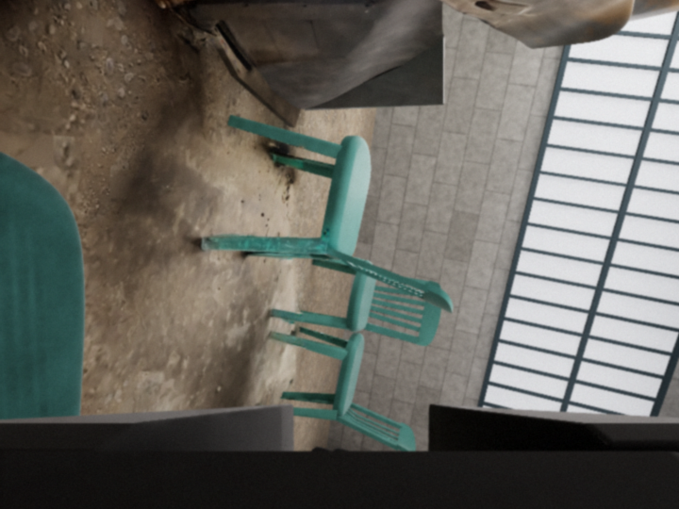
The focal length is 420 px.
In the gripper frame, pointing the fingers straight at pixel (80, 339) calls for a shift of 259 millimetres left and 47 millimetres down.
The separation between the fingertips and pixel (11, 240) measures 325 millimetres.
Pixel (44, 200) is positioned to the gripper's left.
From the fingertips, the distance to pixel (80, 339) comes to 380 millimetres.
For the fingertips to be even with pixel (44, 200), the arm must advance 218 millimetres.
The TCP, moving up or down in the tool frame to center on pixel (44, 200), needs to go 76 millimetres up.
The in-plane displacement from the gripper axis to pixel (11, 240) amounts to 255 millimetres left and 45 millimetres up.
